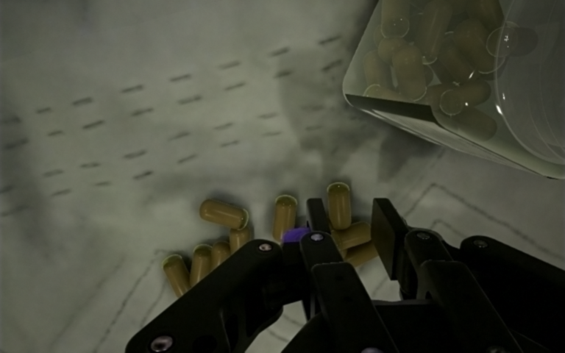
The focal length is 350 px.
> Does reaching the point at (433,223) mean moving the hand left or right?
right
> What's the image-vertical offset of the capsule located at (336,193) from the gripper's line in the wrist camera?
up 0.3 centimetres
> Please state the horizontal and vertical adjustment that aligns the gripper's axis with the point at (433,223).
right 5.9 centimetres, then down 1.8 centimetres
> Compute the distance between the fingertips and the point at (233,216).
about 6.2 centimetres
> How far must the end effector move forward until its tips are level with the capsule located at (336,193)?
about 2.3 centimetres
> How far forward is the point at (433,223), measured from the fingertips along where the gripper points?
about 3.0 centimetres
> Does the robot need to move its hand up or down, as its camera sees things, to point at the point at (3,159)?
up
